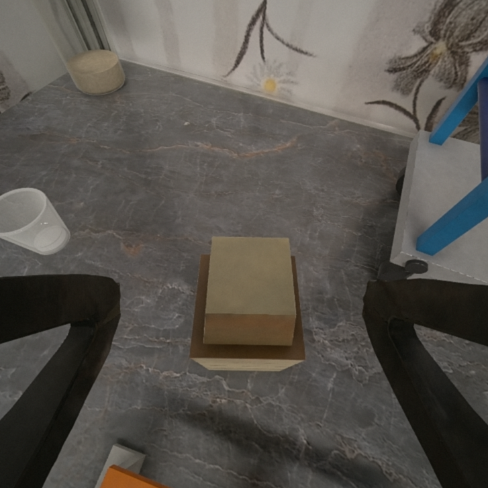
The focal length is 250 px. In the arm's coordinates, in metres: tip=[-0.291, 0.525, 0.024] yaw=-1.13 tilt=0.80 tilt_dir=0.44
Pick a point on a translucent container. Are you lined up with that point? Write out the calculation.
Translucent container: pixel (39, 221)
Going straight down, the gripper lands at: (242, 308)
Error right in the picture ≈ -0.150 m
Error up in the picture ≈ 0.086 m
Picture right, in the arm's axes = (cos(yaw), sin(yaw)) = (cos(-1.13), sin(-1.13)) = (0.427, -0.904)
Picture up, in the arm's axes = (-sin(yaw), cos(yaw)) = (0.904, 0.427)
Move = error right * picture right + error up * picture up = -0.150 * (0.427, -0.904) + 0.086 * (0.904, 0.427) = (0.014, 0.172) m
Target = tip + move = (-0.291, 0.525) + (0.014, 0.172) = (-0.277, 0.697) m
Distance to move = sqrt(0.014^2 + 0.172^2) = 0.173 m
Lined up (within 0.02 m)? 0.173 >= 0.02, so no
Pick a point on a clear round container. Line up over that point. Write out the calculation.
Clear round container: pixel (64, 23)
Going straight down, the gripper lands at: (242, 308)
Error right in the picture ≈ -0.195 m
Error up in the picture ≈ 0.327 m
Picture right, in the arm's axes = (cos(yaw), sin(yaw)) = (cos(-1.13), sin(-1.13)) = (0.427, -0.904)
Picture up, in the arm's axes = (-sin(yaw), cos(yaw)) = (0.904, 0.427)
Move = error right * picture right + error up * picture up = -0.195 * (0.427, -0.904) + 0.327 * (0.904, 0.427) = (0.212, 0.316) m
Target = tip + move = (-0.291, 0.525) + (0.212, 0.316) = (-0.079, 0.841) m
Distance to move = sqrt(0.212^2 + 0.316^2) = 0.381 m
Already lined up (within 0.02 m)? 0.381 >= 0.02, so no
